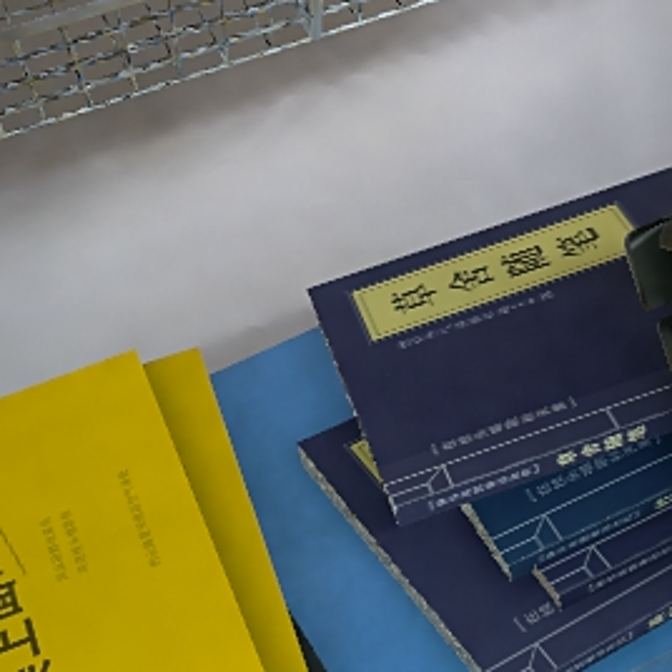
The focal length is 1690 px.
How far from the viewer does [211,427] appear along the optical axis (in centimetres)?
52.1

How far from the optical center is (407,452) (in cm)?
48.8

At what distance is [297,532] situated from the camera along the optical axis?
0.536m

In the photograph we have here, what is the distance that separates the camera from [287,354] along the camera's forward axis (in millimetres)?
607

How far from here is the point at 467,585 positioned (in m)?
0.492

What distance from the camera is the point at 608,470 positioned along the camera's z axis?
0.496 meters

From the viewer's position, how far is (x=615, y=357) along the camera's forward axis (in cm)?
50.0

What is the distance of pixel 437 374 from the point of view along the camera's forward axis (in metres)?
0.516
